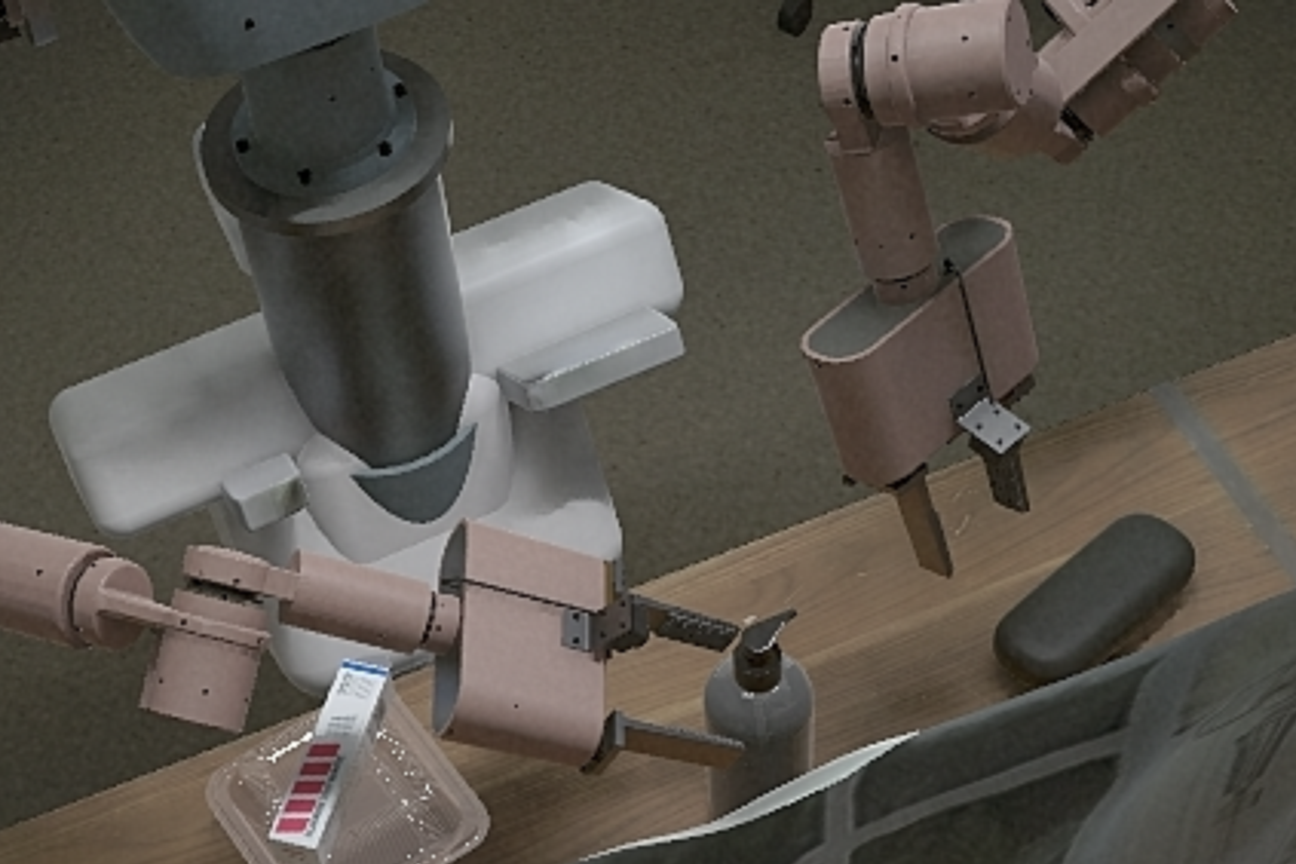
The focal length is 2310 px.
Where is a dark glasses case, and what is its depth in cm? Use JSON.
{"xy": [1119, 605], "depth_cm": 157.7}
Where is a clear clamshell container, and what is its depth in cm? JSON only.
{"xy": [393, 822], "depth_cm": 151.0}
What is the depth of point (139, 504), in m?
1.841
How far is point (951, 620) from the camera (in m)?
1.633
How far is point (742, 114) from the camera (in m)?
3.205
